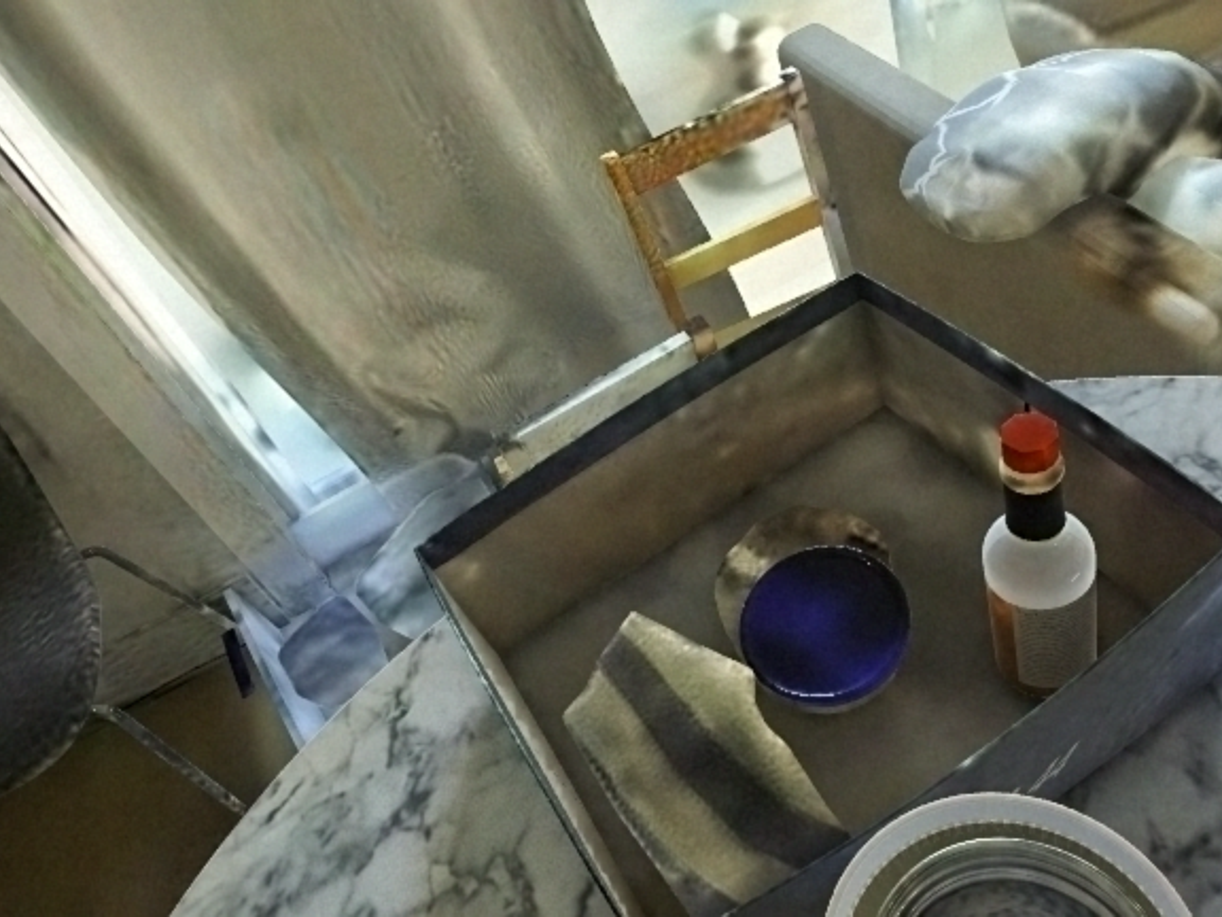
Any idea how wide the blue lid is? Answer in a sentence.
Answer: Edge to edge, the blue lid spans 3.4 in.
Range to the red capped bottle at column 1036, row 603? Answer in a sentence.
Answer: In camera coordinates, the red capped bottle at column 1036, row 603 has a depth of 18.9 in.
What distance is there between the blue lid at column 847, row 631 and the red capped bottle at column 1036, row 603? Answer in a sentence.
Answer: Measured in 3D, the distance from the blue lid at column 847, row 631 to the red capped bottle at column 1036, row 603 is 3.6 in.
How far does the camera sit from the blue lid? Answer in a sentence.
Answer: Looking through the camera, the blue lid is about 20.8 in away.
